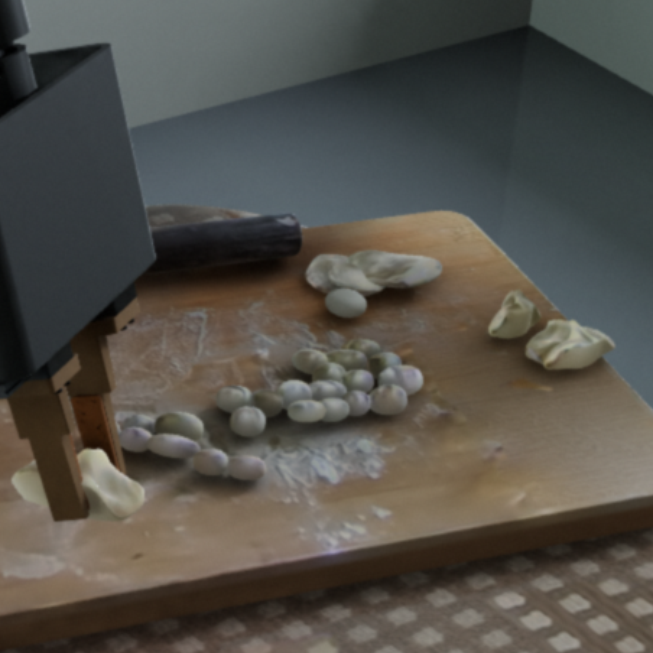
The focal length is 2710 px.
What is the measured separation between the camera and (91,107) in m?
1.022

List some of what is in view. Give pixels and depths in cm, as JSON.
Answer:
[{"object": "dark rolling pin", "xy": [182, 240], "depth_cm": 145.6}, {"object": "dumpling", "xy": [98, 476], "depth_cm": 103.3}]

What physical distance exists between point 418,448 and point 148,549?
16.4 cm

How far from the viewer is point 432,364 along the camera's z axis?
1.410m

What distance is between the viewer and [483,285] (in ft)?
4.881

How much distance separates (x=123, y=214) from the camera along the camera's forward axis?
1041 mm

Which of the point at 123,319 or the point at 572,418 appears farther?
the point at 572,418

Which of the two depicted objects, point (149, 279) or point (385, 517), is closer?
point (385, 517)

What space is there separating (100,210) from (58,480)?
103 mm

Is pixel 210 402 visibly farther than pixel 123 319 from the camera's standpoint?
Yes

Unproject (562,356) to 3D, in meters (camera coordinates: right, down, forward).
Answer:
(0.122, 0.015, 1.405)

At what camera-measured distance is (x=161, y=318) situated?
1428mm

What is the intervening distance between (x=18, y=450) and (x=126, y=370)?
9.4cm

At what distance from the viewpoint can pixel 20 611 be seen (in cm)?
119.7

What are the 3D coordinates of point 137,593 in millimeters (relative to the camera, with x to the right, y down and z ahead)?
(-85, 120, 1219)

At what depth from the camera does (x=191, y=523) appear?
1267 millimetres

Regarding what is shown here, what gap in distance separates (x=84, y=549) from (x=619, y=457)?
28.1 cm

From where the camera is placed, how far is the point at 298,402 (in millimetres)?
1341
